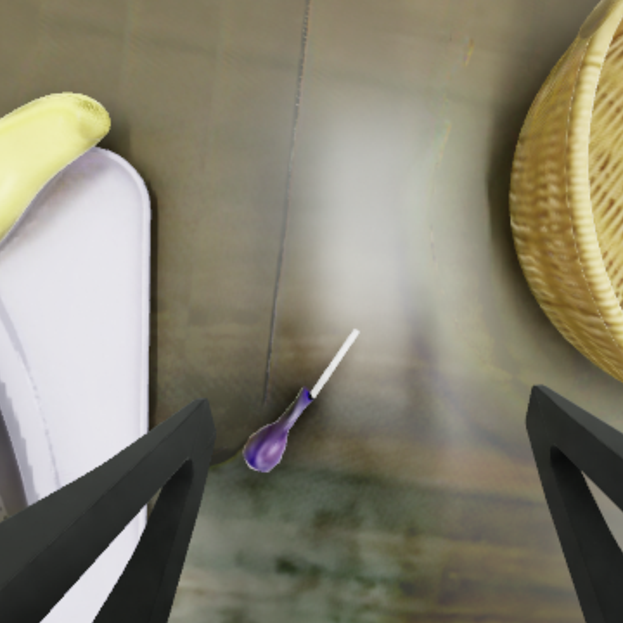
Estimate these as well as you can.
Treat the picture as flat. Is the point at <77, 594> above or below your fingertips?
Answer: Below.
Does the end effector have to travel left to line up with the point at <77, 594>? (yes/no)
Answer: Yes.
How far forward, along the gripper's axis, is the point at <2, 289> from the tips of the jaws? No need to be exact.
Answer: 11 cm.
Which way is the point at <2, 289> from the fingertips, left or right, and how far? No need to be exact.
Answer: 19 cm to the left.
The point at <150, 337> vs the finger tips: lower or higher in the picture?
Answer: Higher.
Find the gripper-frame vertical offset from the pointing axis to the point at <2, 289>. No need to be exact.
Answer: 2 cm down.
